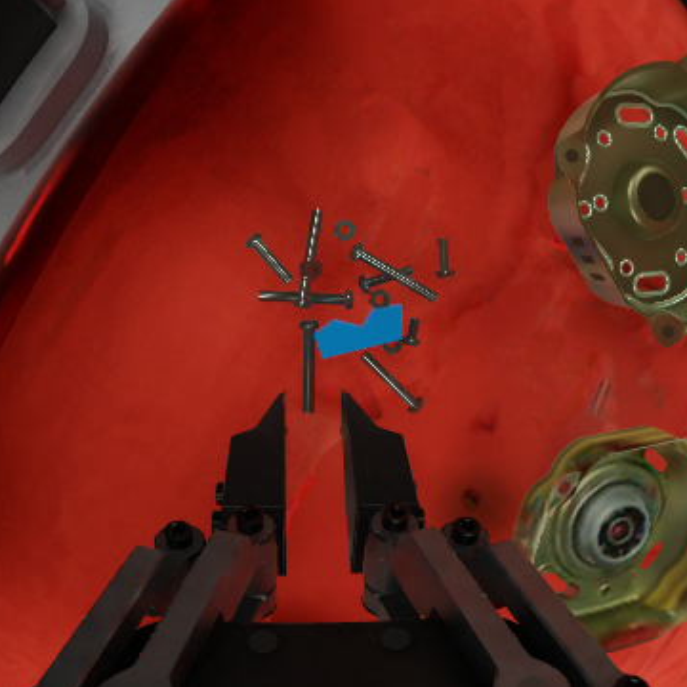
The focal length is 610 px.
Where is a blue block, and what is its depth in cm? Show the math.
Position in the image: (380, 327)
Edge pixels: (317, 341), (402, 320)
Size in pixels = √((402 − 317)² + (341 − 320)²) = 88 px
True size ≈ 2.6 cm
Distance from the camera = focal length × true size ÷ size in pixels = 610 × 2.6 ÷ 88 = 18.0 cm
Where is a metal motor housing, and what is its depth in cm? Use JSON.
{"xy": [630, 170], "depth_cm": 17.3}
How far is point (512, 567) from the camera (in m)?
0.088
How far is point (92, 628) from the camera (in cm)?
7.7
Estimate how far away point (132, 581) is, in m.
0.086
